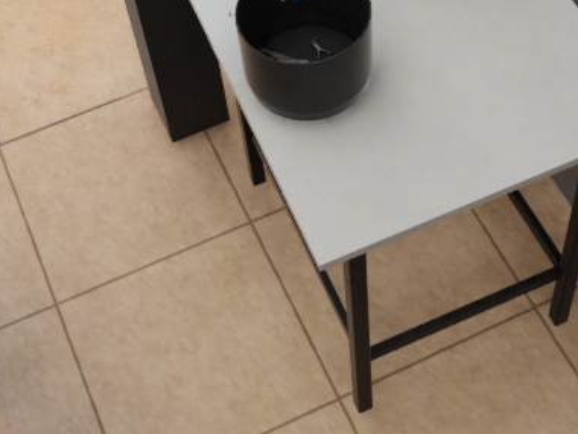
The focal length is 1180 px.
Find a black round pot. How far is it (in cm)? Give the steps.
Position in the image: (346, 26)
Endpoints: (240, 52), (372, 31)
Apparent size = sqrt((372 - 240)**2 + (52 - 31)**2) = 134 px
Physical size ~ 19.9 cm
Distance from the camera = focal length * physical size / apparent size = 1180 * 19.9 / 134 = 175.2 cm
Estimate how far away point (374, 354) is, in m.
2.125
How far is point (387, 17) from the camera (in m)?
1.937
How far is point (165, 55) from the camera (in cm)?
242.5
